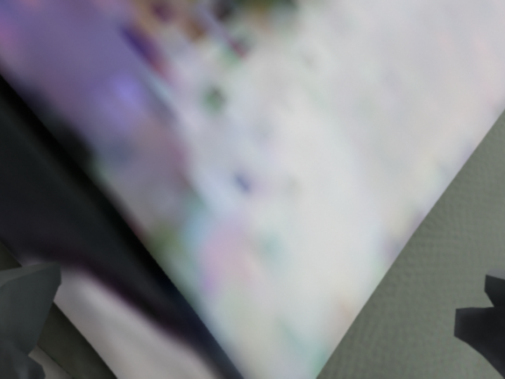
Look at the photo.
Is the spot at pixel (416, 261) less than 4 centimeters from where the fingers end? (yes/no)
no
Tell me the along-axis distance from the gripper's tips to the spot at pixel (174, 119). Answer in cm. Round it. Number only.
1
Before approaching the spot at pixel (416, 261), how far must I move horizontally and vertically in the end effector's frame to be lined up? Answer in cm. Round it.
5 to the right; 3 down
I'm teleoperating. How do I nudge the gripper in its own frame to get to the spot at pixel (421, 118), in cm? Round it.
4 to the right; 3 up; 4 forward
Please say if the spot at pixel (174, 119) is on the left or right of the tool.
left
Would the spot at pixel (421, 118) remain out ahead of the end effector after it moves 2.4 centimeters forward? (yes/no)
yes
